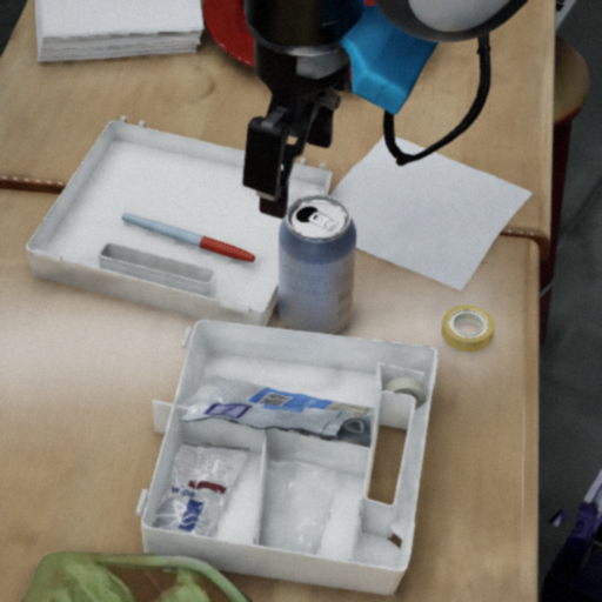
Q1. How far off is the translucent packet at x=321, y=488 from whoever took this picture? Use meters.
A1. 1.14 m

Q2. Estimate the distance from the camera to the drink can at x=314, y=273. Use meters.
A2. 1.19 m

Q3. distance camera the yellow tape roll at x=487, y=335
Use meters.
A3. 1.24 m

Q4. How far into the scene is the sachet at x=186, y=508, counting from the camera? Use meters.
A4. 1.11 m

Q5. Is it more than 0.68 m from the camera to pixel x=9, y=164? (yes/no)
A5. yes

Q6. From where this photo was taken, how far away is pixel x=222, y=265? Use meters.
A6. 1.31 m

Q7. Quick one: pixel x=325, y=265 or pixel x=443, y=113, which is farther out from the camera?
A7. pixel x=443, y=113

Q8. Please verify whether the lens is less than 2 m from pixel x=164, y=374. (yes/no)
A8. yes

